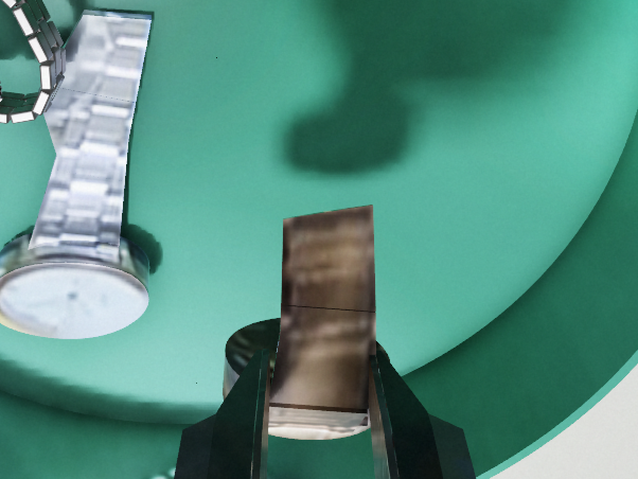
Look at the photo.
Query: Looking from the camera, how much further away is the spot at pixel (x=616, y=467) than the spot at pixel (x=177, y=12)? (Unit: meters) Leave out the unit.
Result: 0.567
Query: Less than 0.53 m between the lens and the silver watch at (x=69, y=243)? (yes/no)
Result: yes
Query: What distance separates the spot at pixel (x=461, y=392) from the camera? (Unit: meters) Leave out the unit.
Result: 0.300
Query: Report the depth value at the spot at pixel (x=207, y=108). (Unit: meters) Leave out the unit.
Result: 0.247
Query: How much further from the lens than the spot at pixel (x=243, y=455) is the spot at pixel (x=69, y=94)? (Unit: meters) Leave out the unit.
Result: 0.099
Query: Range to the spot at pixel (x=272, y=7)? (Unit: meters) Leave out the unit.
Result: 0.232
